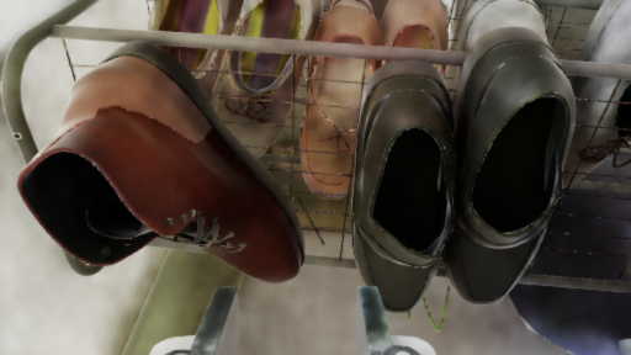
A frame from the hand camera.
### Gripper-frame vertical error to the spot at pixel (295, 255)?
The up/down offset of the spot at pixel (295, 255) from the tool axis, in the gripper's frame, is 12.8 centimetres down.

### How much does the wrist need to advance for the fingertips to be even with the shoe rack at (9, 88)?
That'd be 24.7 centimetres.

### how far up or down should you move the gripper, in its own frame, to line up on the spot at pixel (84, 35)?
The up/down offset of the spot at pixel (84, 35) from the tool axis, in the gripper's frame, is 10.4 centimetres up.

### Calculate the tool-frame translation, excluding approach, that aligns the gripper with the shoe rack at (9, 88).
The alignment correction needed for the shoe rack at (9, 88) in the tool frame is 24.7 centimetres left and 5.9 centimetres up.

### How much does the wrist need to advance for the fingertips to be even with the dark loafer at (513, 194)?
That'd be 29.8 centimetres.

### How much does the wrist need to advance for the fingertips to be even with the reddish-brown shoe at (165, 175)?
That'd be 19.9 centimetres.

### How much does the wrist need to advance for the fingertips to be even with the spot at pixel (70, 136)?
That'd be 16.4 centimetres.

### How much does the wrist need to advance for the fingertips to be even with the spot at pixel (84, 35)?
That'd be 30.4 centimetres.

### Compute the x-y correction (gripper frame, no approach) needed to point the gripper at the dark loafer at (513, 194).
The gripper should go 20.3 centimetres right and 4.8 centimetres down.

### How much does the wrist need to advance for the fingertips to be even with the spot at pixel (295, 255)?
That'd be 32.9 centimetres.

